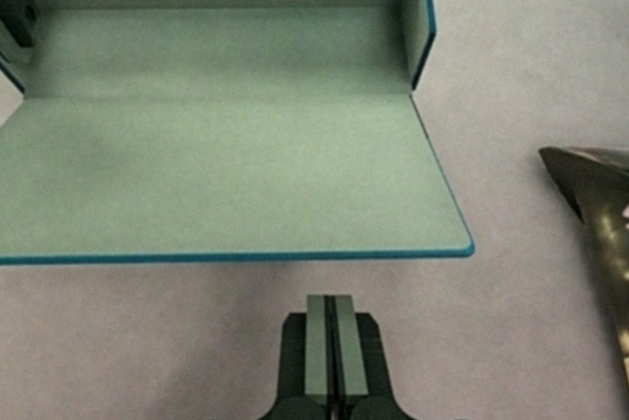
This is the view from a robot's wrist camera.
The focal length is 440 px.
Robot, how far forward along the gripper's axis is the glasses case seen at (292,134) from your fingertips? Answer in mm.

56 millimeters

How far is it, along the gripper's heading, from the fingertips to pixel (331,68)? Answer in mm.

96 millimeters

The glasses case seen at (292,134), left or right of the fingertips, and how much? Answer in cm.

Left by 1.1 centimeters

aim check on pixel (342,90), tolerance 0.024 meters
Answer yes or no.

No

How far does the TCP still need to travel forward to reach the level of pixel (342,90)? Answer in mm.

87 millimeters

